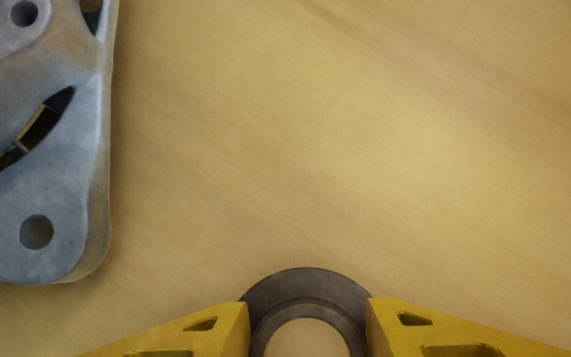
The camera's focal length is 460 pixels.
1. Say the depth of the dark flanged ring at column 309, row 289. [millimeters]
From the viewpoint of this photo, the dark flanged ring at column 309, row 289 is 99 mm away.
2. How far is it from the dark flanged ring at column 309, row 289 over to the spot at column 411, row 155 in millimeters?
The real-world distance between the dark flanged ring at column 309, row 289 and the spot at column 411, row 155 is approximately 56 mm.
3. Compute the depth of the spot at column 171, row 261 in camera coordinates. [millimeters]
The distance between the lens and the spot at column 171, row 261 is 132 mm.
4. What's the z-distance of the spot at column 222, row 20 from the camera in millimeters?
The spot at column 222, row 20 has a depth from the camera of 144 mm.
5. Need depth of the spot at column 560, row 271 from the camera. [millimeters]
The spot at column 560, row 271 appears at a camera distance of 126 mm.
6. Between the spot at column 441, row 235 and the spot at column 356, row 350, which is at greater depth?
Of the pair the spot at column 441, row 235 and the spot at column 356, row 350, the one farther out is the spot at column 441, row 235.
7. Would the spot at column 411, row 155 be more than 79 mm from the camera in this shot? Write 1 for yes and 0 for no.
1
8. Depth reading at the spot at column 434, row 244 in millimeters?
From the viewpoint of this photo, the spot at column 434, row 244 is 129 mm away.
